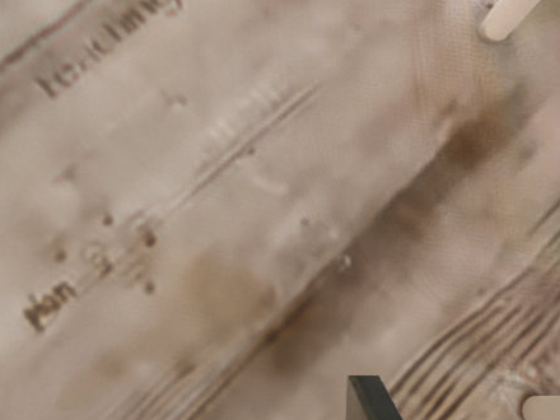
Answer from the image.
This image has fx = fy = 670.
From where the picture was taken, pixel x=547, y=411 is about 0.479 m away.
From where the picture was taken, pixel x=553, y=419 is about 0.473 m away.
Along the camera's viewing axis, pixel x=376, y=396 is 0.139 m out.
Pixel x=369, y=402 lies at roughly 0.137 m from the camera.
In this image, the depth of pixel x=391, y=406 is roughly 0.136 m.
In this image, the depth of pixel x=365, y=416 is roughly 0.132 m.
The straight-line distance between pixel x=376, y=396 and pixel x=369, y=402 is 0.003 m.
